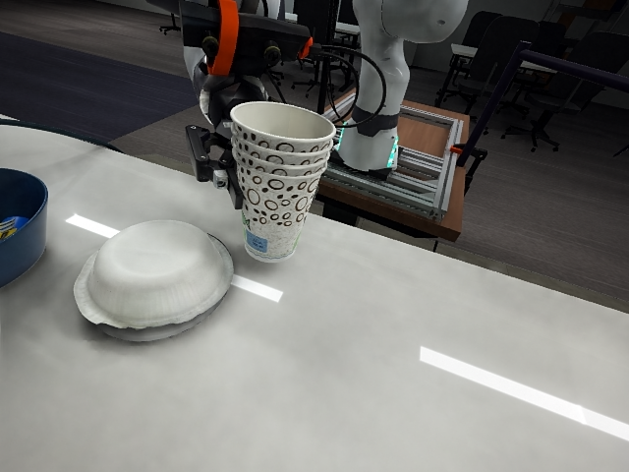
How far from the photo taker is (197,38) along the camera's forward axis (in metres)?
0.267

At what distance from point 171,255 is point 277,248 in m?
0.107

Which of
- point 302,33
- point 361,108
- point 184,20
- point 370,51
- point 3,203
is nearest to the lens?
point 184,20

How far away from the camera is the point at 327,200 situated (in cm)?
78.7

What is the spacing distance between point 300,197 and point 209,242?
12.7cm

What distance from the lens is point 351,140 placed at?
2.258 feet

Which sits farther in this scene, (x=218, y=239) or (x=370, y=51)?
(x=370, y=51)

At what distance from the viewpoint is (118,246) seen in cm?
26.4

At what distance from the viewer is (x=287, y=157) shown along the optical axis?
0.684 ft

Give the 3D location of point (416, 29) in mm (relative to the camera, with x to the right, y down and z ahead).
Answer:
(182, -368, 480)

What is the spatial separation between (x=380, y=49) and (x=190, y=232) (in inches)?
21.75

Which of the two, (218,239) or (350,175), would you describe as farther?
(350,175)

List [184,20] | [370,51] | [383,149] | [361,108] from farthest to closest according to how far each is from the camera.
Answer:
[383,149] > [361,108] > [370,51] > [184,20]

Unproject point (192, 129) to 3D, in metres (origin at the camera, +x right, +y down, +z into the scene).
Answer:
(-0.126, -0.110, 0.276)

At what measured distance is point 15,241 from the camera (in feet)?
0.815

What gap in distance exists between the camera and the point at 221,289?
29.4 centimetres

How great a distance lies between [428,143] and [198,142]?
3.222 ft

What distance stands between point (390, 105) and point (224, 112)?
440mm

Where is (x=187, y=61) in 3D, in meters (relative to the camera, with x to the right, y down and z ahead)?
(-0.176, -0.241, 0.371)

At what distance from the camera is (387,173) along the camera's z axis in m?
0.697

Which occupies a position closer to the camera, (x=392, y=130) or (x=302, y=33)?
(x=302, y=33)

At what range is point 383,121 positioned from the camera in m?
0.629

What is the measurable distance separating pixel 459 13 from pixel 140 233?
23.37 inches
